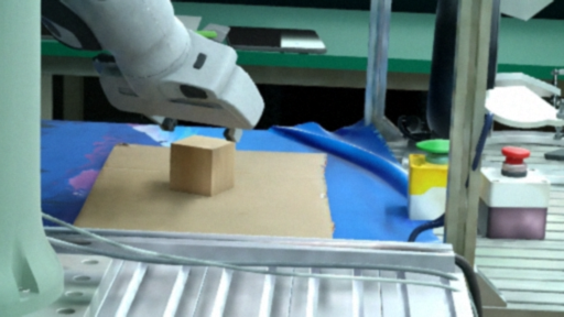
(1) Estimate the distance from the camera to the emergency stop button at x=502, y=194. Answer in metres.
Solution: 1.77 metres.
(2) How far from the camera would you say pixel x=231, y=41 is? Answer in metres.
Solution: 3.02 metres.
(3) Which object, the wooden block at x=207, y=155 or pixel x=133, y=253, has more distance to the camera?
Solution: The wooden block at x=207, y=155.
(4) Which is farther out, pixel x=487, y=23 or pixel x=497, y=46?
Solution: Pixel x=497, y=46.
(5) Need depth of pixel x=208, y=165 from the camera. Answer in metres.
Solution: 1.88 metres.
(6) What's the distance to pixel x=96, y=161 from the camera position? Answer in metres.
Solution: 2.09 metres.
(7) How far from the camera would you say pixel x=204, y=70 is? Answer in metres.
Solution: 1.74 metres.
